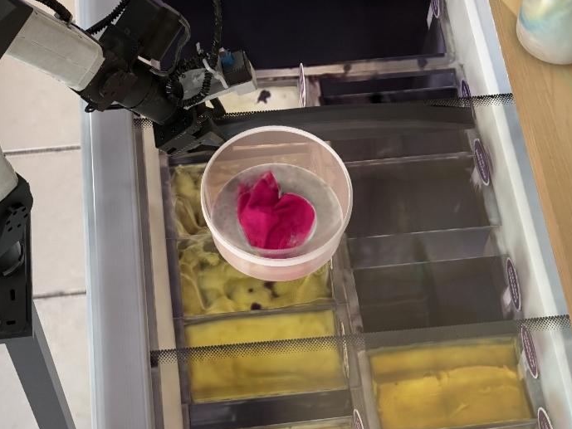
The range from the camera to point column 184, row 49 is 2.02 meters.
The picture puts the translucent plastic container at column 283, row 149 at a depth of 1.50 meters.
The camera is separated from point column 341, row 92 by 2.19 meters.
